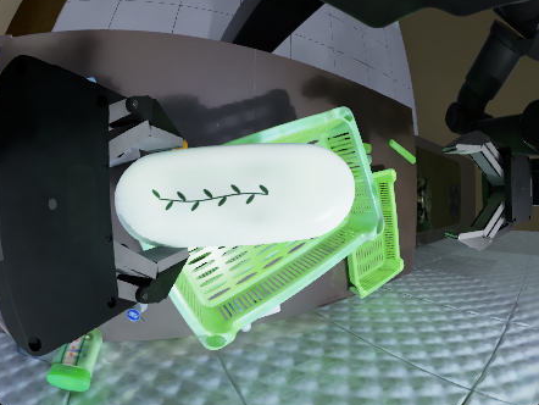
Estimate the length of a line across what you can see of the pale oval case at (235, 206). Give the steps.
True size ≈ 6.1 cm
Opposite edges: (232, 144), (237, 244)
Apparent size = √((237 - 232)² + (244 - 144)²) = 100 px
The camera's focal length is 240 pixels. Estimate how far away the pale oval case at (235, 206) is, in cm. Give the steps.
Depth = focal length × true size / apparent size = 240 × 6.1 / 100 = 14.6 cm
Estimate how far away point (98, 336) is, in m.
0.286
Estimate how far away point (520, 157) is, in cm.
18.1
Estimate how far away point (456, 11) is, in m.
0.230
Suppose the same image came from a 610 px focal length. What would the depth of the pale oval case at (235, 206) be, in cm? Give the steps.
Depth = focal length × true size / apparent size = 610 × 6.1 / 100 = 37.2 cm
